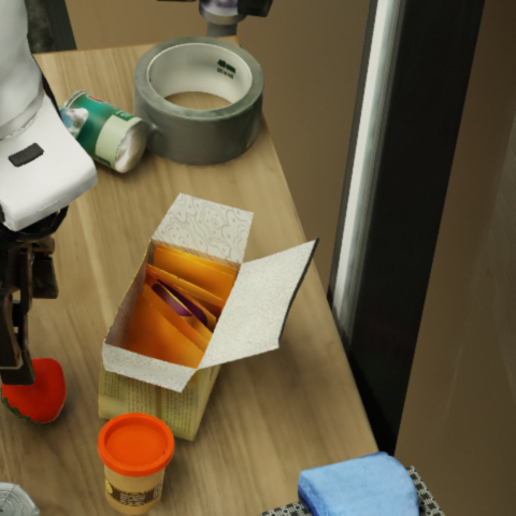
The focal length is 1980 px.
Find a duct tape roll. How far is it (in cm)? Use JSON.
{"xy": [190, 144], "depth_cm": 157.4}
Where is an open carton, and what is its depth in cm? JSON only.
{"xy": [190, 225], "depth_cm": 140.7}
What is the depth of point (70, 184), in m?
1.168
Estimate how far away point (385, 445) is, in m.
1.610
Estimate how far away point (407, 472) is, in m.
1.267
